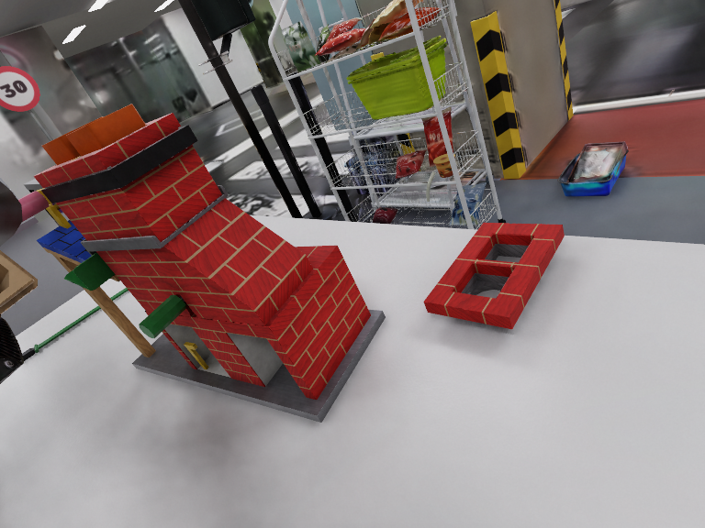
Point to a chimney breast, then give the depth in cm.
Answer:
(262, 357), 41.1 cm

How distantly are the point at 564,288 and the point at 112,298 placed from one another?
0.752 m

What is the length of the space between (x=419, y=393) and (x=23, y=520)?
400 mm

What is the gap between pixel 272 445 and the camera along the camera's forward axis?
14.42 inches

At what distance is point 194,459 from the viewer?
1.270 feet

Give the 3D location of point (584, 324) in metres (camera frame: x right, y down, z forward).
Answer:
(0.187, 0.049, 0.344)

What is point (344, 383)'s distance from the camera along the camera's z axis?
390 mm

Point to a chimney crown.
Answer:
(459,287)

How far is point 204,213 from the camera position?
0.356 m

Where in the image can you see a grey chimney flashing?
(137, 244)

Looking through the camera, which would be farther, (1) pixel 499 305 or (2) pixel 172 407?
(2) pixel 172 407

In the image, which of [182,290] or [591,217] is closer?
[182,290]

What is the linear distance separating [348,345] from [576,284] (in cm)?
21.5

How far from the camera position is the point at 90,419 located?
503 mm

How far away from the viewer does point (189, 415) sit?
440 millimetres

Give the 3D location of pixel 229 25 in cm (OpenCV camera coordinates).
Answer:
(-55.2, -107.0, 190.6)

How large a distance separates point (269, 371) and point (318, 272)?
119 millimetres

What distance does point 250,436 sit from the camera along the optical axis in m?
0.384

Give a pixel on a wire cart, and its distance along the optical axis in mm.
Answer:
(451, 5), 1485 mm

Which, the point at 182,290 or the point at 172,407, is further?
the point at 172,407

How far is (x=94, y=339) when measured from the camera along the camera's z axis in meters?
0.682
